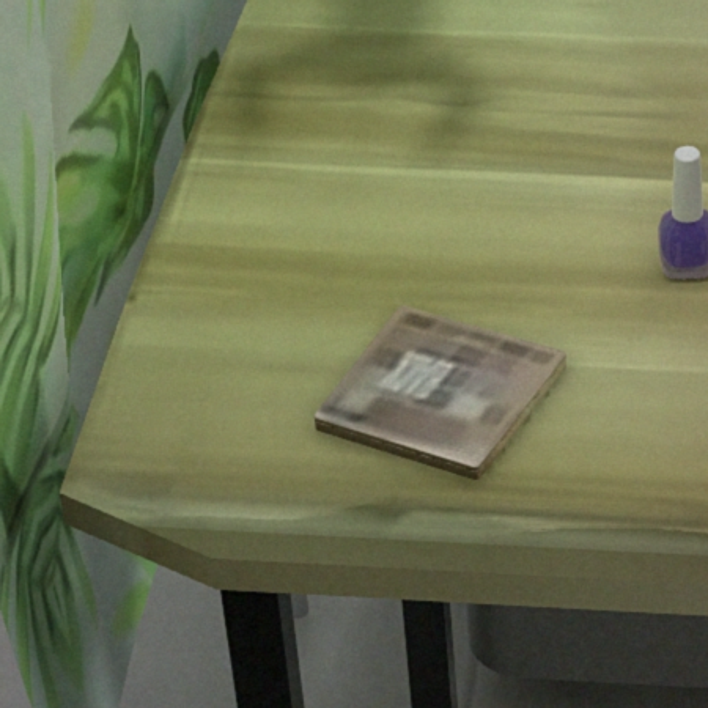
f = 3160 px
- the purple nail polish bottle seen at (686, 244) depth from viewpoint: 1.72 m
- estimated width of the pinkish-brown eyeshadow palette: 0.10 m
- the pinkish-brown eyeshadow palette camera distance: 1.65 m
